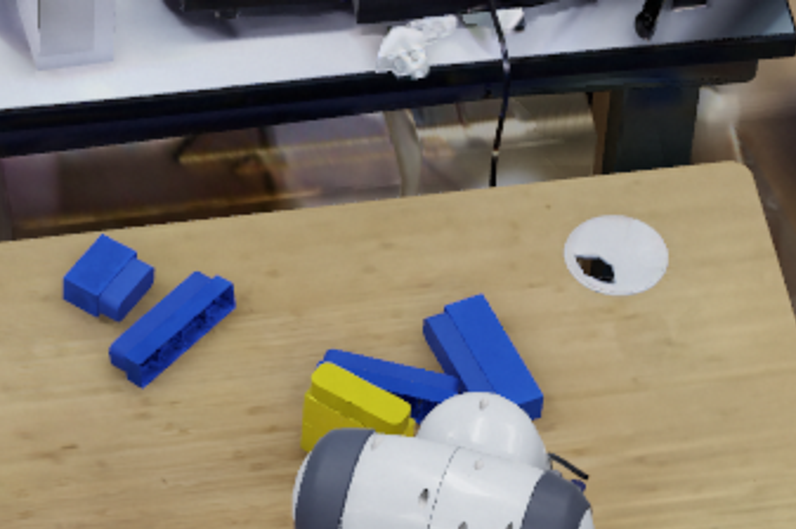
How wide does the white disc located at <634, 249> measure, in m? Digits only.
0.09
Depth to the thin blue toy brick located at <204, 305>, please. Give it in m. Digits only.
4.82
